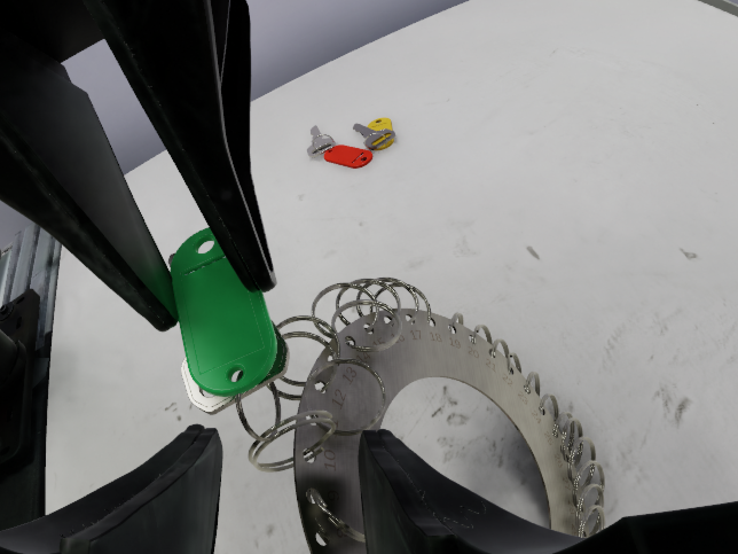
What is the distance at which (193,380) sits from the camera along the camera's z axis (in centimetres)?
12.6

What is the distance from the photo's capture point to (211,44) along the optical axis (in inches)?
3.49

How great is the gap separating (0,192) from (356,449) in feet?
0.377

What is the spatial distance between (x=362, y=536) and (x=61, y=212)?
106mm

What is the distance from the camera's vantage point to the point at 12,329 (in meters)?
0.443

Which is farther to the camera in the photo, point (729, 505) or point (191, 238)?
point (191, 238)

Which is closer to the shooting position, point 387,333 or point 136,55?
point 136,55

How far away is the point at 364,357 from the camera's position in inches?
7.15

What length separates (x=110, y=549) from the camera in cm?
5.8

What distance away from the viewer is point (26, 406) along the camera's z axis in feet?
1.219

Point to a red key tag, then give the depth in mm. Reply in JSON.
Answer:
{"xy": [351, 153], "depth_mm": 463}

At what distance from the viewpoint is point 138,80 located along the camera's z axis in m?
0.088

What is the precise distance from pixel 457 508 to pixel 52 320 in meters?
0.477

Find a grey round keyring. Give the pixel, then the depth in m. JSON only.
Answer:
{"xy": [403, 352], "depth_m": 0.195}

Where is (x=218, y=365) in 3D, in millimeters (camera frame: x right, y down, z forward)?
(-33, 19, 123)

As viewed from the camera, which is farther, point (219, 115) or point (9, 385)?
point (9, 385)

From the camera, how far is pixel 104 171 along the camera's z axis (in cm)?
12.4

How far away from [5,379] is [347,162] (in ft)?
1.072

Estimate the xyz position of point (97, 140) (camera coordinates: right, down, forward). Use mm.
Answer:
(-66, -35, 128)
